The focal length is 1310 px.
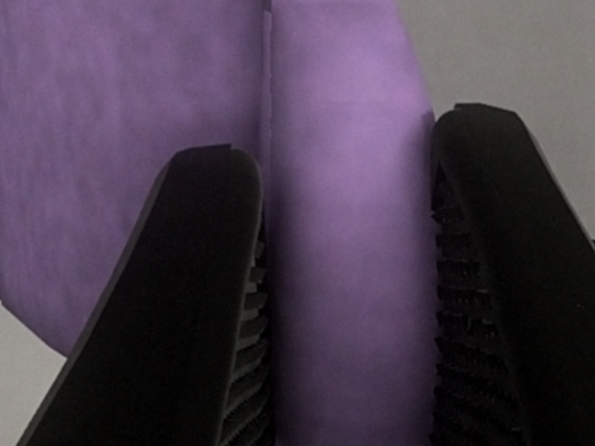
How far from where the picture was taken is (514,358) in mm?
70

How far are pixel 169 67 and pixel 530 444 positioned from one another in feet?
0.230

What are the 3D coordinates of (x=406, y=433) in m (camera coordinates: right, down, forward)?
(0.008, 0.015, 0.094)

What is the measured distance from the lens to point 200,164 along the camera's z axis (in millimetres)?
89

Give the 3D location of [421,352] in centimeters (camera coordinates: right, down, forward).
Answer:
(0.9, 0.9, 9.2)

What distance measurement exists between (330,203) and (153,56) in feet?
0.142

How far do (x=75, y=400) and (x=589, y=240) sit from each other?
3.1cm

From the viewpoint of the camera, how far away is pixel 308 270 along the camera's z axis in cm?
9.2

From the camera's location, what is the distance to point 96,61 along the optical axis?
0.136 meters

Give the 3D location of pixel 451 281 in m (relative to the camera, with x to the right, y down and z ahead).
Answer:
(0.010, 0.004, 0.089)

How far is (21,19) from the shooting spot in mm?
148

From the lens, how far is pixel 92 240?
143 millimetres

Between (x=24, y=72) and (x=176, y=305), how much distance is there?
8.2 cm

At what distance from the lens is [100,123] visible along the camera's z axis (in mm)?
137

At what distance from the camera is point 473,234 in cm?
7.9

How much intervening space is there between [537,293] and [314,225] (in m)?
0.022

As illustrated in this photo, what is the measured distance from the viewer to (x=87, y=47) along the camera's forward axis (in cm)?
13.7
